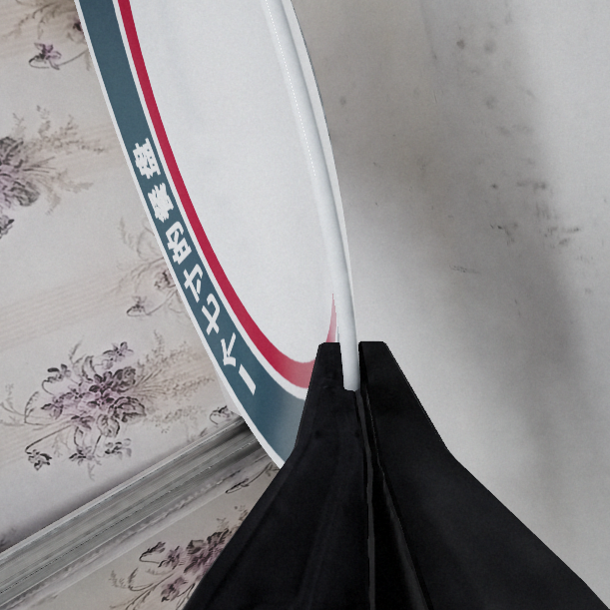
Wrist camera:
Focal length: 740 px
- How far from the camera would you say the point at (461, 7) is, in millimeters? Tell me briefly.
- The estimated depth of the point at (461, 7) from the camera is 301 millimeters.
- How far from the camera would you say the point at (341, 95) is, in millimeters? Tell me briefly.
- The estimated depth of the point at (341, 95) from the camera is 387 millimeters.
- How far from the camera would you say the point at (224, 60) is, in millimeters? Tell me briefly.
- The estimated depth of the point at (224, 60) from the camera is 162 millimeters.
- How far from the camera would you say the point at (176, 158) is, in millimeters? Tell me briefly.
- The estimated depth of the point at (176, 158) from the camera is 236 millimeters.
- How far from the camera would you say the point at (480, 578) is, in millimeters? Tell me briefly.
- The estimated depth of the point at (480, 578) from the camera is 75 millimeters.
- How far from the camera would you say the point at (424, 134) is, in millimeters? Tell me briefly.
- The estimated depth of the point at (424, 134) from the camera is 349 millimeters.
